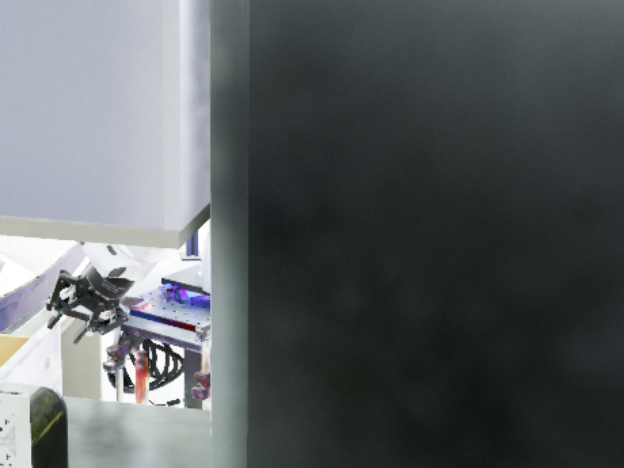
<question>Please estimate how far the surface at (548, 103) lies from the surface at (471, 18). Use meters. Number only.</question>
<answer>0.12</answer>
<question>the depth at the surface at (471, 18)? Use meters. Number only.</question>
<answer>1.80</answer>
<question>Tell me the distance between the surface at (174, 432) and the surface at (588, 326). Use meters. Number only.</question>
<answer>0.89</answer>
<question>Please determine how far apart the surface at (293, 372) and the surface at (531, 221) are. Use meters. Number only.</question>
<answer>0.32</answer>
